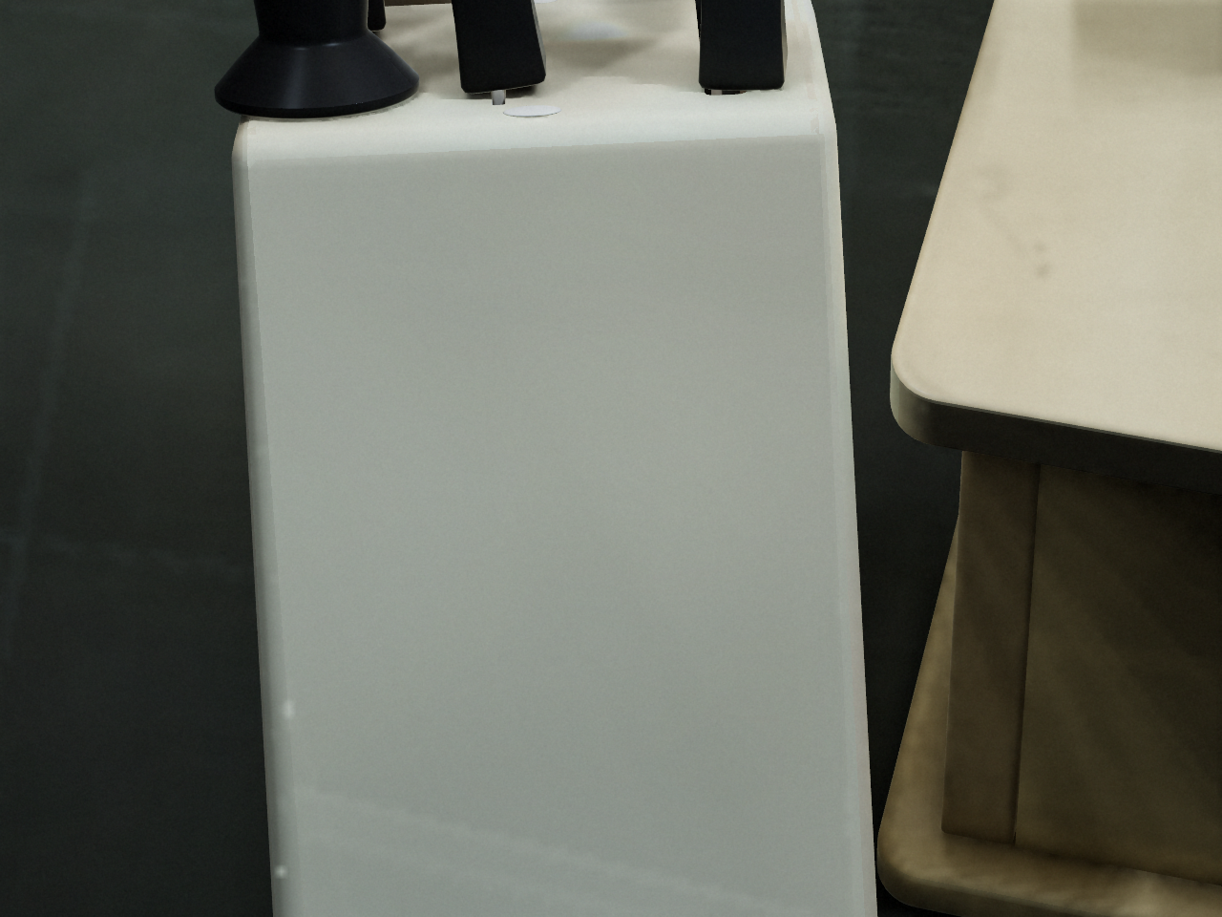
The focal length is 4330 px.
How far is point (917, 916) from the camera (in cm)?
58.6
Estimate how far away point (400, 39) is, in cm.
53.5
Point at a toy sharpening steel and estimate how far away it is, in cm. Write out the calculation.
Location: (323, 50)
Edge pixels: (236, 59), (402, 59)
Size in the image = 402 - 236 = 166 px
Physical size: about 1.9 cm
Depth = focal length * physical size / size in the image = 4330 * 1.9 / 166 = 49.6 cm
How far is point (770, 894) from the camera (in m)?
0.524
